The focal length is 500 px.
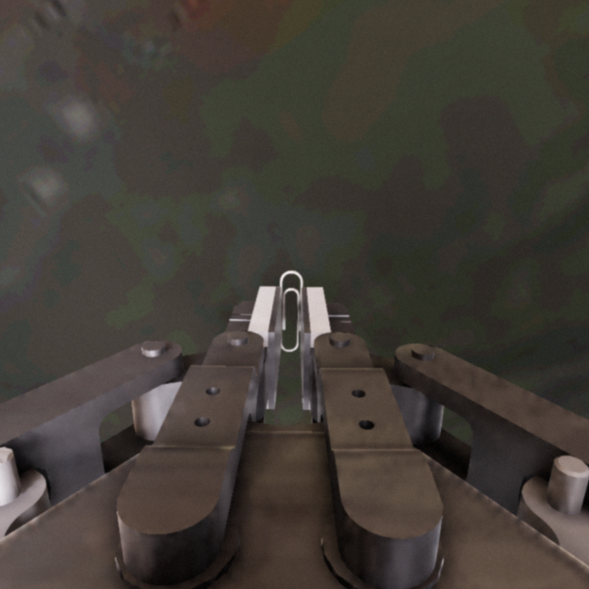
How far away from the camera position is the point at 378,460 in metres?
0.07

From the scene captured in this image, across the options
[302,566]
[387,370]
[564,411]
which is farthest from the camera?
[387,370]

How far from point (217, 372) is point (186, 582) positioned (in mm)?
39

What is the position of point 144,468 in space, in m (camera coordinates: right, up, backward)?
(-0.019, -0.022, -0.064)

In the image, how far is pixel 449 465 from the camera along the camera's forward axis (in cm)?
10.6

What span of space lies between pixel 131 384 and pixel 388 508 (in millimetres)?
60

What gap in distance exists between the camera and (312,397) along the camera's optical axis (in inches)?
4.68

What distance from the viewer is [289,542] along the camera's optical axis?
64 mm

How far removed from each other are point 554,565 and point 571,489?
1.8 cm

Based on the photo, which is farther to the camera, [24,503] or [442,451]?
[442,451]

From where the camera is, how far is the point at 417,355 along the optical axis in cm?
10.8

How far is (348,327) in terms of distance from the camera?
0.446 feet

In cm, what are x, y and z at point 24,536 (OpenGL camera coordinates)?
(-3.5, -3.1, -6.5)

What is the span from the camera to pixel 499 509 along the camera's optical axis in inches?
2.77

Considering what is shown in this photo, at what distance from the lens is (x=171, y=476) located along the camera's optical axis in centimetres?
6.3
